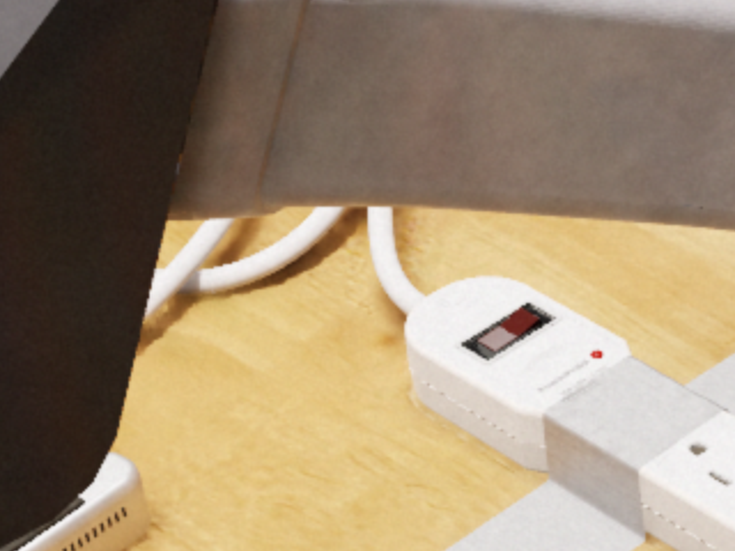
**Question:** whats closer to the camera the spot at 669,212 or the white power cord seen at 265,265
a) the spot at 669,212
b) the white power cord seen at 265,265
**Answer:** a

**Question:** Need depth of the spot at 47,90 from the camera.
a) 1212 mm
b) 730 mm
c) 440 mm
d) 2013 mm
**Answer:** c

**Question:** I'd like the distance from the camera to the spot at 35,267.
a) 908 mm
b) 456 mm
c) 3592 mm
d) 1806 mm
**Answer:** b

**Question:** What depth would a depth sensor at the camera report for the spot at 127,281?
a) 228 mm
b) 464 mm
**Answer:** b

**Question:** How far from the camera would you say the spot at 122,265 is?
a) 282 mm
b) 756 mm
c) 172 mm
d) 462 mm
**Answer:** d

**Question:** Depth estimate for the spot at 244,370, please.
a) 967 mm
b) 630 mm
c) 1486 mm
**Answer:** a

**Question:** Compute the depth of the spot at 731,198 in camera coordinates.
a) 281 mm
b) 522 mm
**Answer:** b

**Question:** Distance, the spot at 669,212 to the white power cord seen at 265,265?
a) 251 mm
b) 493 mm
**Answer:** b

